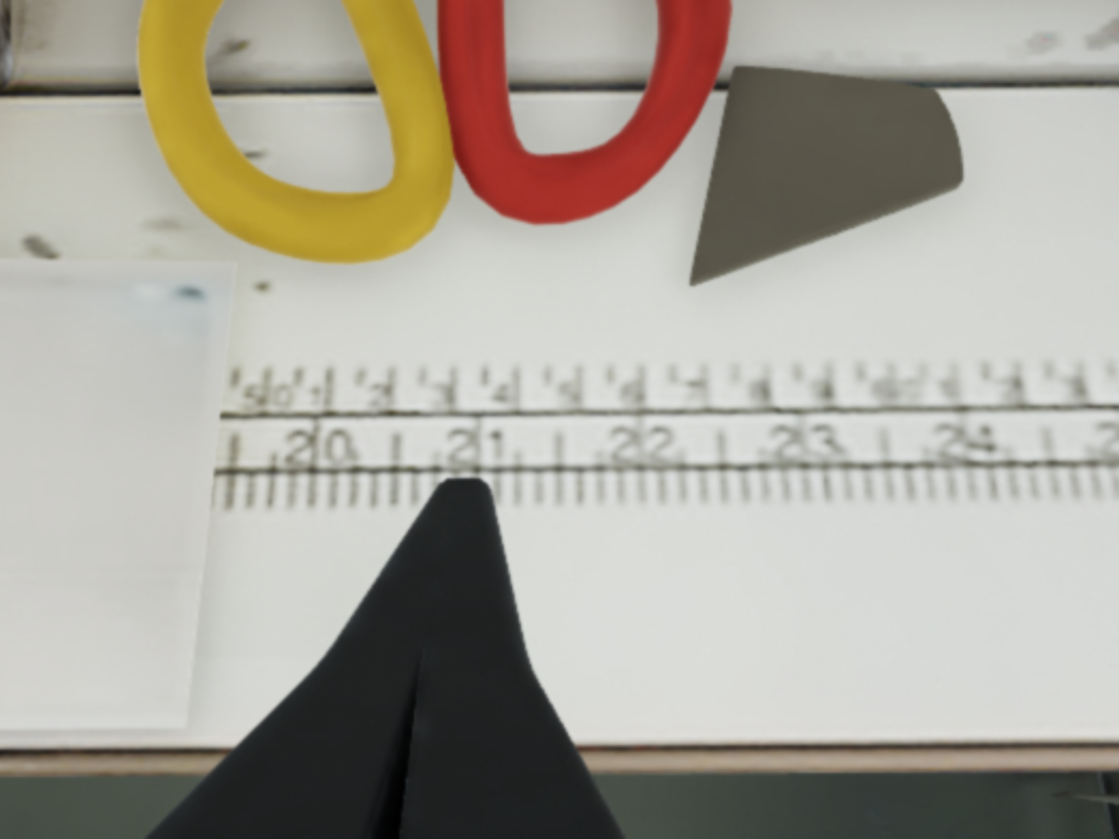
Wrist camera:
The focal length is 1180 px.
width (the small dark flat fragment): 4 cm
